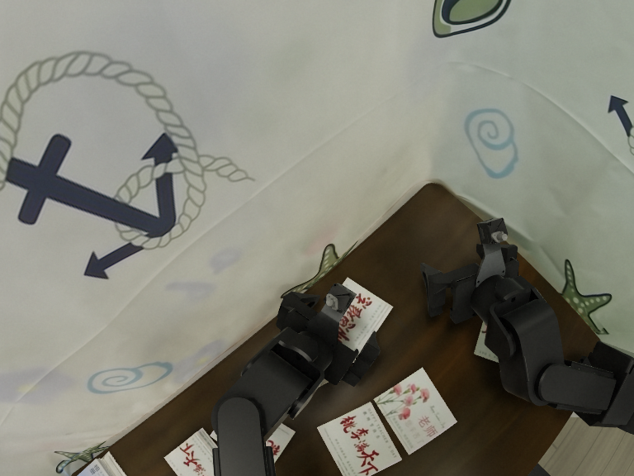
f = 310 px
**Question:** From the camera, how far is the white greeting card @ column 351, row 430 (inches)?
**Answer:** 15.7 inches

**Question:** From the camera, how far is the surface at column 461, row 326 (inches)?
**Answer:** 17.9 inches

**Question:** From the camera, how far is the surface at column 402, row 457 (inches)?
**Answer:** 14.7 inches

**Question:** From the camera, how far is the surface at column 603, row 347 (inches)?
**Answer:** 10.8 inches

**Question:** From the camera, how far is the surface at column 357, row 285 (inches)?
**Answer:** 19.8 inches

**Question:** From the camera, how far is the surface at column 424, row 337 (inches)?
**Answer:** 17.9 inches

